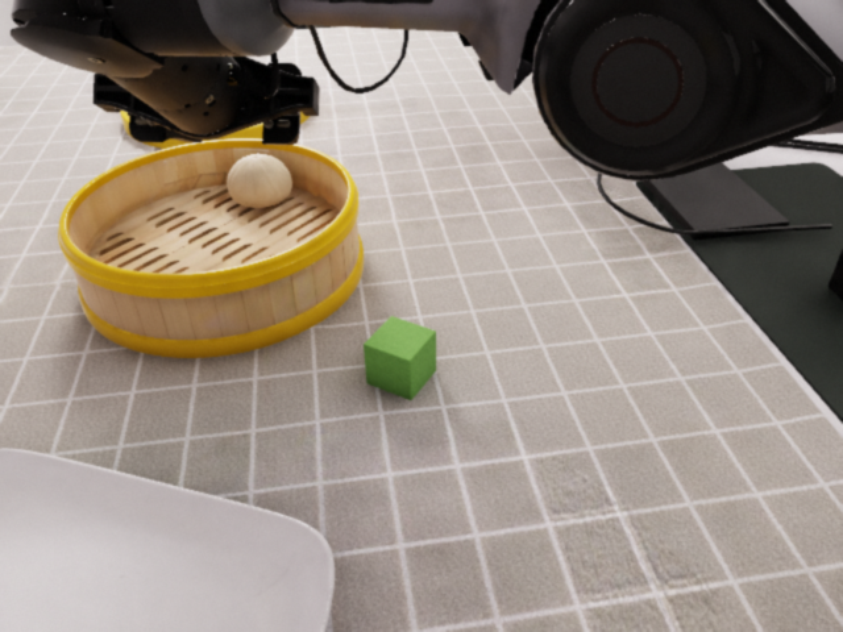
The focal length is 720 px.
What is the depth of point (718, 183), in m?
0.672
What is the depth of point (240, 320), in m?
0.483
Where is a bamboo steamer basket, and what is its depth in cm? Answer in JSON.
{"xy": [162, 254], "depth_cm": 55.1}
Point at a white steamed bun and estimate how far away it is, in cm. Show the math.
Location: (257, 170)
Endpoints: (226, 181), (292, 181)
Span in pixels = 292 − 226 = 66 px
Physical span ≈ 5.3 cm
Depth = focal length × physical span ÷ span in pixels = 720 × 5.3 ÷ 66 = 57.8 cm
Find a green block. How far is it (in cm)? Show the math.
Location: (393, 371)
Endpoints: (388, 392), (411, 322)
Span in pixels = √((411 − 388)² + (392 − 322)²) = 74 px
Physical span ≈ 4.7 cm
Depth = focal length × physical span ÷ span in pixels = 720 × 4.7 ÷ 74 = 45.7 cm
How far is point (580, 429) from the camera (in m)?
0.433
